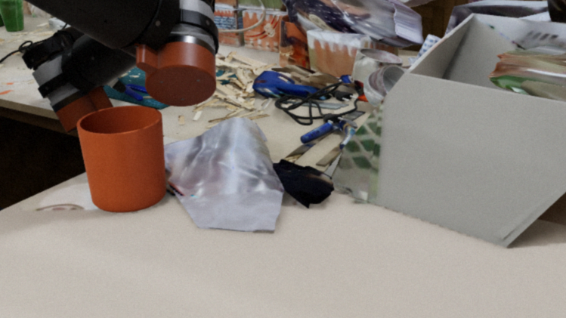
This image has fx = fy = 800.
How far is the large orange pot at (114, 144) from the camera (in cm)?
101.0
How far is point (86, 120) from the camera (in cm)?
104.6
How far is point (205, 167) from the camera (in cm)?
110.8
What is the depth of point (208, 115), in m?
1.353
